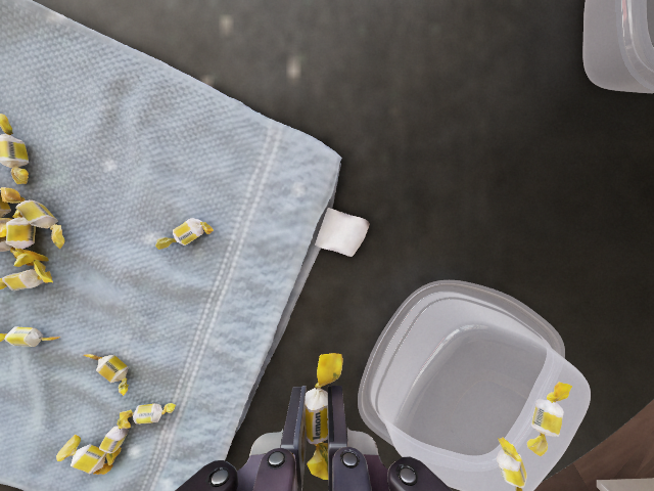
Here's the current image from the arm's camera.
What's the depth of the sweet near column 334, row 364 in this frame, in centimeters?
12.9 cm, roughly.
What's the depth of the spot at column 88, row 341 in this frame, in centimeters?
24.3 cm, roughly.
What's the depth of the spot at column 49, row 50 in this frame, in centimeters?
21.5 cm, roughly.
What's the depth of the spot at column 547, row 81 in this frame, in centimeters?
23.1 cm, roughly.
